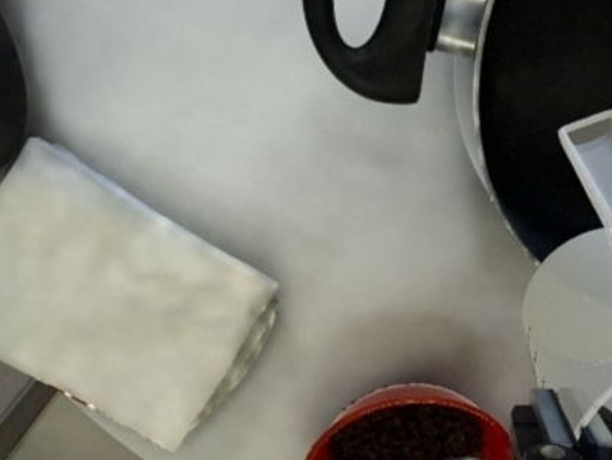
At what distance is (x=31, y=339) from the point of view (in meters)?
0.405

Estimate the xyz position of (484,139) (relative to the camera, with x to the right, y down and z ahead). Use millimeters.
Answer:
(114, -55, 330)

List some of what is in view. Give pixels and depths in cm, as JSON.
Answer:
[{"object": "white cloth", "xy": [92, 264], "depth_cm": 37.8}]

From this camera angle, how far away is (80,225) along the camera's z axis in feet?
1.208

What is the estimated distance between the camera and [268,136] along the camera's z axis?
0.357 metres

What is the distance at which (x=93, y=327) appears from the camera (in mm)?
394

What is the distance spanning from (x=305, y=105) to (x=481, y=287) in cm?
17.2

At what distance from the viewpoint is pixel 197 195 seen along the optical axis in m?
0.377

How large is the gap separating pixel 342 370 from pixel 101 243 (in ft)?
0.599

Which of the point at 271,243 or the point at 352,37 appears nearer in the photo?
the point at 352,37

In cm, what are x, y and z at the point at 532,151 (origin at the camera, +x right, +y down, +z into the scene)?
(15.0, -5.0, 33.8)

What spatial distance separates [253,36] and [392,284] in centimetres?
17.8

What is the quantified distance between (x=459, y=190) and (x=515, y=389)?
0.587 feet

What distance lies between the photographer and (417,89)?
0.237m

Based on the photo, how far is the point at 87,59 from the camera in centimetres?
35.3

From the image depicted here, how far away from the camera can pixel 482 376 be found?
16.13 inches
